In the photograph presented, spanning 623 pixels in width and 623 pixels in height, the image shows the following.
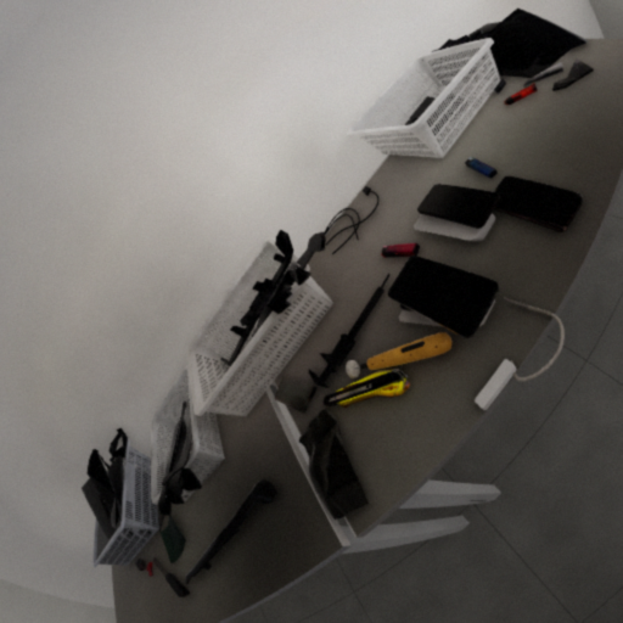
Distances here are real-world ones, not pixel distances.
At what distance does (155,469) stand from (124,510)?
17.3 centimetres

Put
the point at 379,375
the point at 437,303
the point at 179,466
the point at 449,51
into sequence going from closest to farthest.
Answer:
the point at 437,303
the point at 379,375
the point at 179,466
the point at 449,51

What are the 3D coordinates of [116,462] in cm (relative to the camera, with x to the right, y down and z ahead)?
(-60.9, 47.3, 78.9)

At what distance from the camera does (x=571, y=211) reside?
32.4 cm

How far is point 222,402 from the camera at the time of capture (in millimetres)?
624

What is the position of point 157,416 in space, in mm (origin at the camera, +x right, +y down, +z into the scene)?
(-489, 335, 897)

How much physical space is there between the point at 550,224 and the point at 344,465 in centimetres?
45.3

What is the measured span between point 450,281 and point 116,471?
1.03 metres

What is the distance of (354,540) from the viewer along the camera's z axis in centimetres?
46.3

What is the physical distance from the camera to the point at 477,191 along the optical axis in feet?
1.47

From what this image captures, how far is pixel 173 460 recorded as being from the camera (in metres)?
0.65

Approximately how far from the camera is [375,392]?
1.480 ft

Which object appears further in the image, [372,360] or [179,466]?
[179,466]

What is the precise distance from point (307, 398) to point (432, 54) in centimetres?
96.0

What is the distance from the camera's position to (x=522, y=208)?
1.284 feet

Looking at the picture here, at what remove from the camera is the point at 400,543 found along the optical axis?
0.57 meters

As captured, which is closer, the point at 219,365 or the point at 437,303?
the point at 437,303
